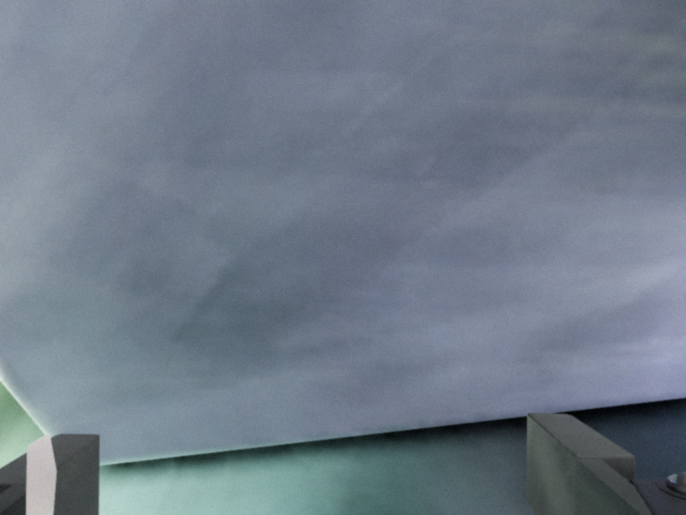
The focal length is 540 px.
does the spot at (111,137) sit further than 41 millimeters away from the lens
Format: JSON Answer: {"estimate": true}
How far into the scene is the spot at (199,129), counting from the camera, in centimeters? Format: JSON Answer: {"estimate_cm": 7.2}
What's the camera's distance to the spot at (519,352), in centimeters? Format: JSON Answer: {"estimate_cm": 10.3}
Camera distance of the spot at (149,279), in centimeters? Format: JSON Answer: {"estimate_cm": 8.8}
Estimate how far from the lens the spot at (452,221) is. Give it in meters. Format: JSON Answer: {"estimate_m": 0.083}
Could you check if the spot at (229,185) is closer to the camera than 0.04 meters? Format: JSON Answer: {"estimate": false}
